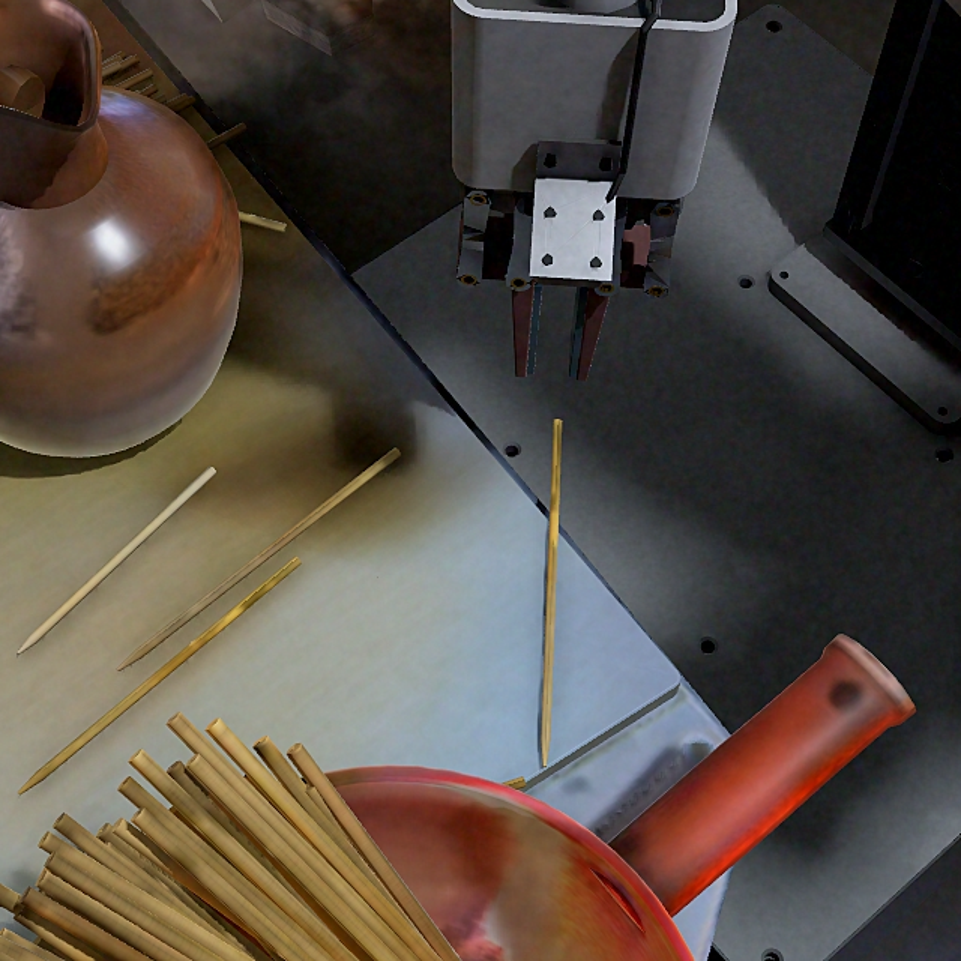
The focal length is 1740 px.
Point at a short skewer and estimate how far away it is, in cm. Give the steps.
Pixel: (277, 578)
Opposite edges: (18, 794), (298, 559)
Apparent size = √((298 - 18)² + (794 - 559)²) = 366 px
True size ≈ 14.1 cm
Distance from the camera = focal length × true size / apparent size = 1740 × 14.1 / 366 = 67.0 cm
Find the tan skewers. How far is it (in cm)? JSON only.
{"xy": [296, 840], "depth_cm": 55.0}
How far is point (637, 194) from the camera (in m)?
0.589
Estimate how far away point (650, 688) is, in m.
0.682
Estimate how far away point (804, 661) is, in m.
1.078
